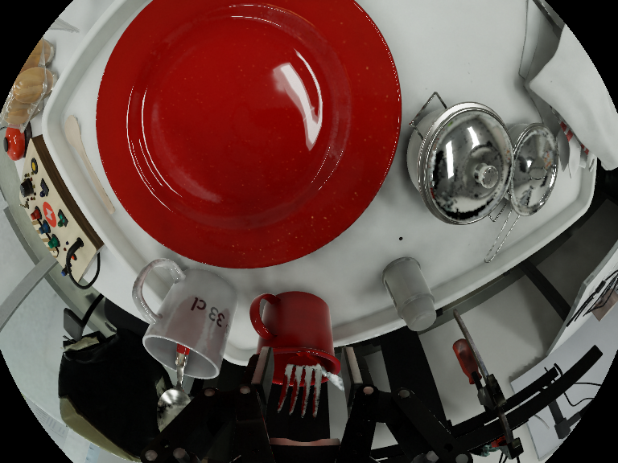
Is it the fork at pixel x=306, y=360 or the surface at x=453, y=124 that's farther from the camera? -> the fork at pixel x=306, y=360
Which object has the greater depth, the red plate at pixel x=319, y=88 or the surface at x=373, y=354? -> the surface at x=373, y=354
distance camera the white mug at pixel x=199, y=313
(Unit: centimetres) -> 18.4 centimeters
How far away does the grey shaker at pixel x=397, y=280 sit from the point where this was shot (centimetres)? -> 20.6 centimeters
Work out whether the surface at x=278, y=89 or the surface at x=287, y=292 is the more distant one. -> the surface at x=287, y=292
